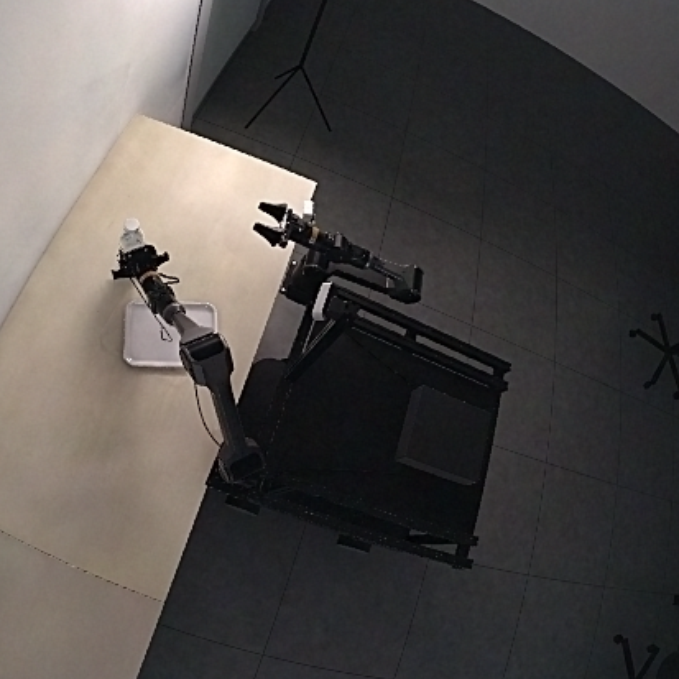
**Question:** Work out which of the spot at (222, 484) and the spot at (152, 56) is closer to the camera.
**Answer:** spot at (222, 484)

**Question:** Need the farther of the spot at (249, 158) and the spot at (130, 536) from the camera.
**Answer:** spot at (249, 158)

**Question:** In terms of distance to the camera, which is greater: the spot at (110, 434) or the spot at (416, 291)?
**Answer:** spot at (416, 291)

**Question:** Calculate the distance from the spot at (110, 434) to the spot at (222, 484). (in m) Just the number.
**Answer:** 0.3

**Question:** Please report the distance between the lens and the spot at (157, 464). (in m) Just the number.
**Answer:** 1.3

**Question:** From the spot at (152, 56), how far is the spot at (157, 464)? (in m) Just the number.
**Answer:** 1.3

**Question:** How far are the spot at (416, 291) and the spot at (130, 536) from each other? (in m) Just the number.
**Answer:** 1.0

